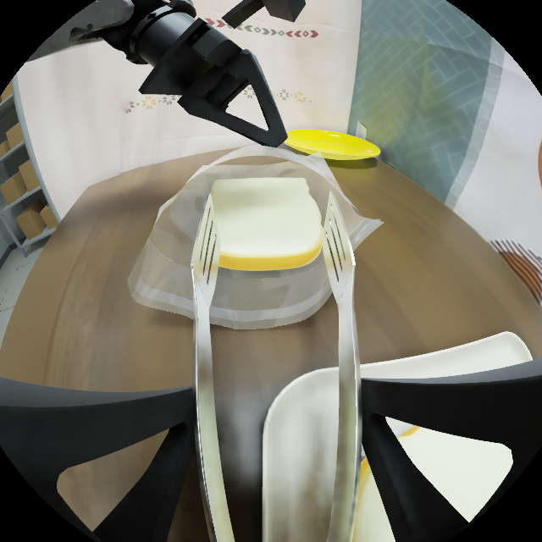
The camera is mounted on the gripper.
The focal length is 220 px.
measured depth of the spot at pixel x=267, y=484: 6.4 centimetres
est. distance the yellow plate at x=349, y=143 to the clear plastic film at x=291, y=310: 44.8 centimetres
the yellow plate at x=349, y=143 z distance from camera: 41.7 centimetres
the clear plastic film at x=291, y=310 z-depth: 13.3 centimetres
